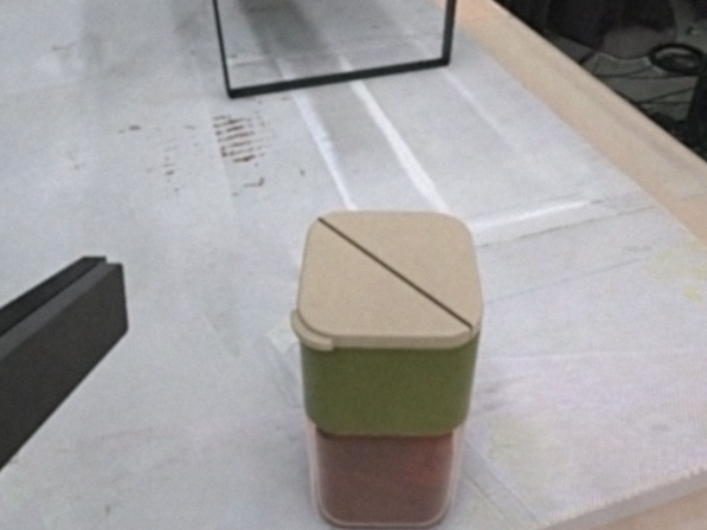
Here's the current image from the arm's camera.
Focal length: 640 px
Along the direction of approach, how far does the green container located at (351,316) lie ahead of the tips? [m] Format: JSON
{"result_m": 0.088}

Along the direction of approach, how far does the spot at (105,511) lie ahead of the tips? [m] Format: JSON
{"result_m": 0.142}

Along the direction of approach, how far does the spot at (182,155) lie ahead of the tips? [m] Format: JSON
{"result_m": 0.385}

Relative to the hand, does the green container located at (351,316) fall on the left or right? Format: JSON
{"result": "left"}

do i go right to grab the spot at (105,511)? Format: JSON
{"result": false}

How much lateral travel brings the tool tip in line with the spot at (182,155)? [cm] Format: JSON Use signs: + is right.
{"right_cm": -15.8}

